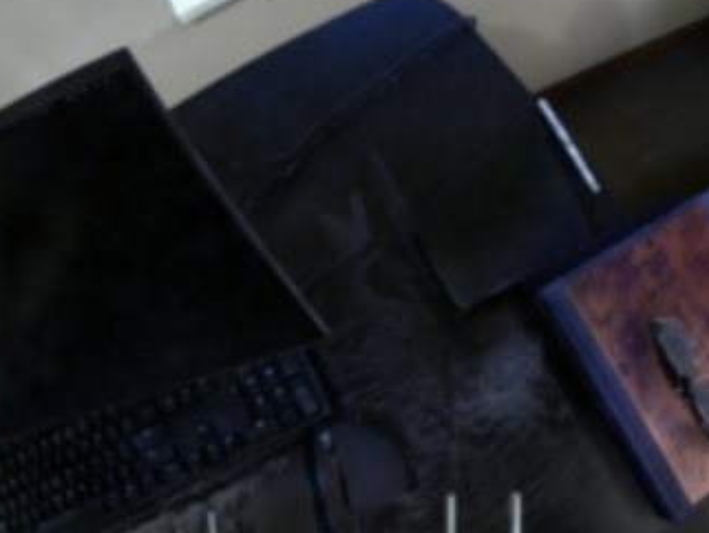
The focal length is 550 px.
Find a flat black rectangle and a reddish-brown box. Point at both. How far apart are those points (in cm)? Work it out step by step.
Flat black rectangle: at (504, 217), depth ~ 52.6 cm
Reddish-brown box: at (679, 461), depth ~ 42.2 cm
Offset across the image ~ 25.9 cm
Depth offset = 52.6 - 42.2 = 10.4 cm
Straight-line distance = sqrt(offset across the image**2 + depth offset**2) = sqrt(25.9**2 + 10.4**2) = 27.9 cm
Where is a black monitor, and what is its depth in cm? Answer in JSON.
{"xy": [45, 299], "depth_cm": 21.6}
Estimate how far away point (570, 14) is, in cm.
104.3
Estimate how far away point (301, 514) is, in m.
0.461
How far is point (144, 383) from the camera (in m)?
0.372
